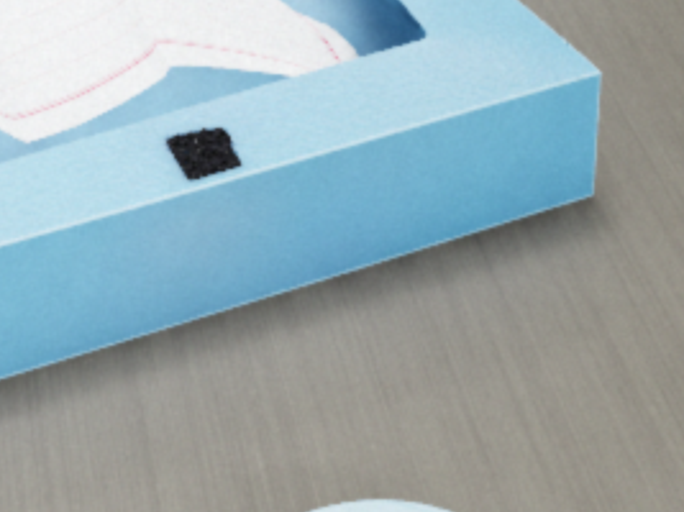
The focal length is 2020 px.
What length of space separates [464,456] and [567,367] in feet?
0.200

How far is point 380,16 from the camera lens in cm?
93.1

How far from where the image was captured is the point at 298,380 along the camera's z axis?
72.4cm

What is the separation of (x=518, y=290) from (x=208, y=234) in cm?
12.0

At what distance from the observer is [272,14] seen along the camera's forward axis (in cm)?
88.3

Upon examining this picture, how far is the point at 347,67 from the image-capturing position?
2.562 ft

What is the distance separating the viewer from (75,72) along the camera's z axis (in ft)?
2.610

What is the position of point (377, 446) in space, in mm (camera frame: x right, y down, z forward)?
(12, 66, 693)

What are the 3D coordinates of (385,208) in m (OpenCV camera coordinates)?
(0.016, -0.018, 0.765)

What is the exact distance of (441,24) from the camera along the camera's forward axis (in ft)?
2.647

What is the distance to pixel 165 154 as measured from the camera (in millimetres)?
738

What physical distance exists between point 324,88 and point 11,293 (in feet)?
0.484

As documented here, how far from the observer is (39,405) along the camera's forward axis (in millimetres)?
715

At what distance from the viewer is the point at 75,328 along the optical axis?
2.391 ft

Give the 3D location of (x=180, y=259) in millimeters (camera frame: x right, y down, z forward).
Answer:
(-59, 1, 734)
